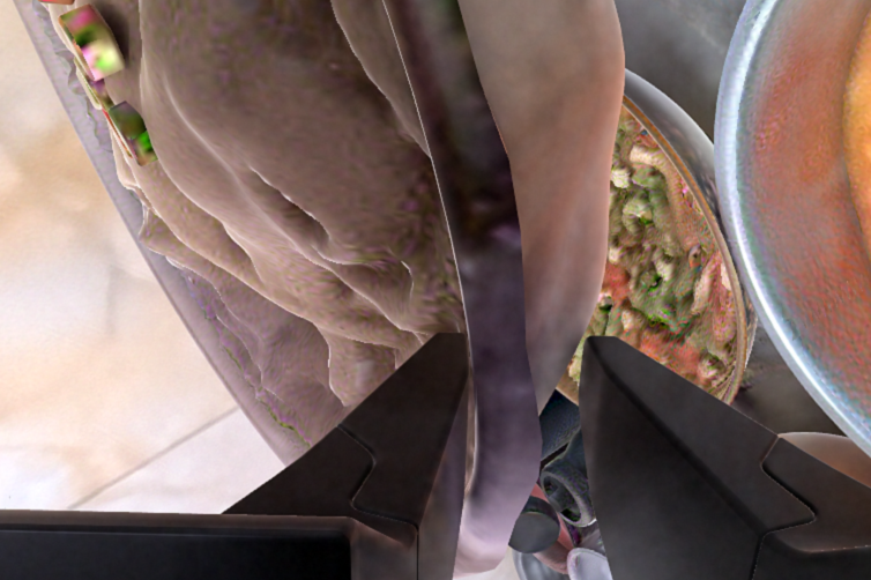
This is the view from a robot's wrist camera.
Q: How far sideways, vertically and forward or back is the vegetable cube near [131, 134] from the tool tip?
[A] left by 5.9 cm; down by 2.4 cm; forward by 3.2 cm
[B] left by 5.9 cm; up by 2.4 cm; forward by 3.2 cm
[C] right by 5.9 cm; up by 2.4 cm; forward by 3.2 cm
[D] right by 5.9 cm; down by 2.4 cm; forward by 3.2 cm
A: [B]
